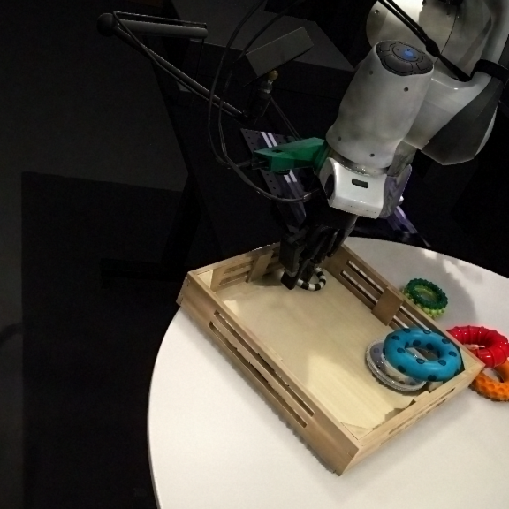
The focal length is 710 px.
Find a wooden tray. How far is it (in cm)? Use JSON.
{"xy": [315, 376], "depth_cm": 90.1}
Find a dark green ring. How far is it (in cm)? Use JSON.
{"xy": [434, 287], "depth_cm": 109.9}
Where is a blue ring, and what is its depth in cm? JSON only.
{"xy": [418, 366], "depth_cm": 88.5}
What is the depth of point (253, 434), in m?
0.806
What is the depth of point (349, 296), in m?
1.053
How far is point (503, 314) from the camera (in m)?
1.134
